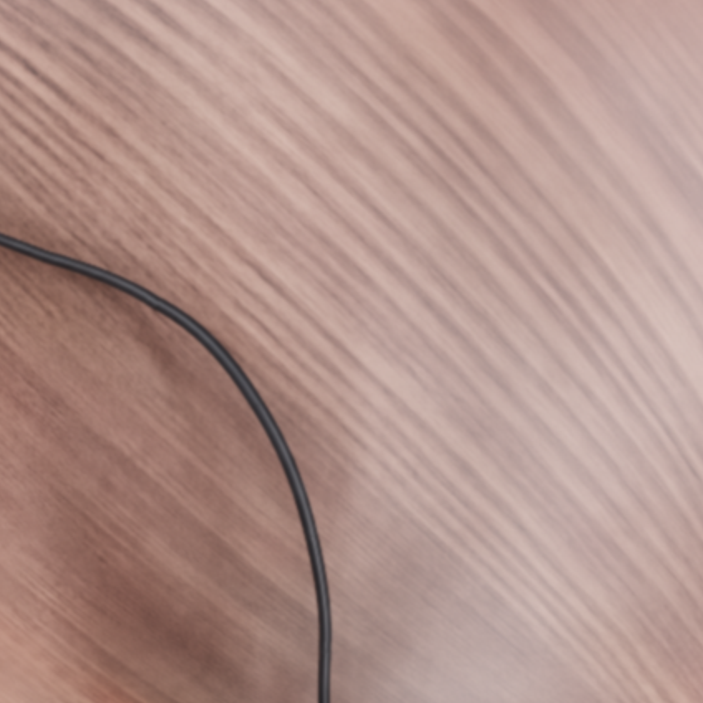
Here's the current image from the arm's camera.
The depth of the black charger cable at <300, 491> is 151 mm.
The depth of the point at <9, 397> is 174 mm.
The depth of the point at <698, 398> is 191 mm.
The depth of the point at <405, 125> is 168 mm.
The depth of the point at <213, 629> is 194 mm.
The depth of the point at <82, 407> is 176 mm.
